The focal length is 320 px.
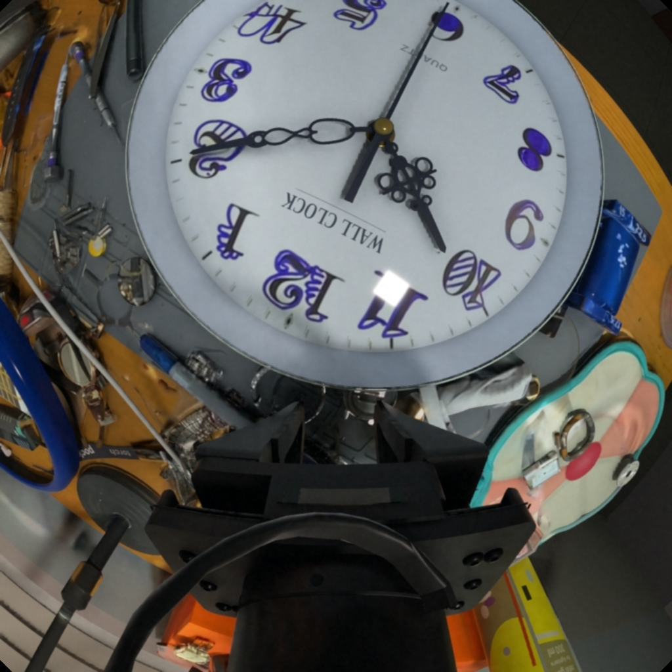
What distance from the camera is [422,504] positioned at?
0.069 meters

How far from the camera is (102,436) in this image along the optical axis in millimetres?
196

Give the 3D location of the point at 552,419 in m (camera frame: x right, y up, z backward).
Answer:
(0.150, -0.058, -0.183)

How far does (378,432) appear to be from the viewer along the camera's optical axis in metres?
0.152

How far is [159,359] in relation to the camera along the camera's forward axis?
165 mm

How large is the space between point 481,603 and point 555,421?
0.164 meters

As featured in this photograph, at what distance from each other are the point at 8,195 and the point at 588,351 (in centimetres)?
43.8

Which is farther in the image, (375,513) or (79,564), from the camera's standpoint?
(79,564)

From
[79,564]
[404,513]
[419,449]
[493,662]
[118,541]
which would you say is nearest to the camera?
[404,513]

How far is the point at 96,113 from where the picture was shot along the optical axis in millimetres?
130

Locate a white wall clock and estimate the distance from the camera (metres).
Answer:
(304, 135), 0.107 metres

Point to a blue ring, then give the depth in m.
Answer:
(61, 446), 0.169 m

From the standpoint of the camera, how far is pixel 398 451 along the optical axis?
10.6cm

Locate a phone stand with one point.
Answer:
(121, 506)

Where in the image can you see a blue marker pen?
[178,368]

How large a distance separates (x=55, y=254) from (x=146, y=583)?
0.343 metres

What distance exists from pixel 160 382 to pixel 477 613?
30.7cm

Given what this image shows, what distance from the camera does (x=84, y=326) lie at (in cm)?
17.3

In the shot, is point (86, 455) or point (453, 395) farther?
point (86, 455)

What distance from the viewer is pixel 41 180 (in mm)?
140

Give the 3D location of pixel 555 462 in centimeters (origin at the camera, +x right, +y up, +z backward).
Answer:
(16.2, -9.4, -18.7)
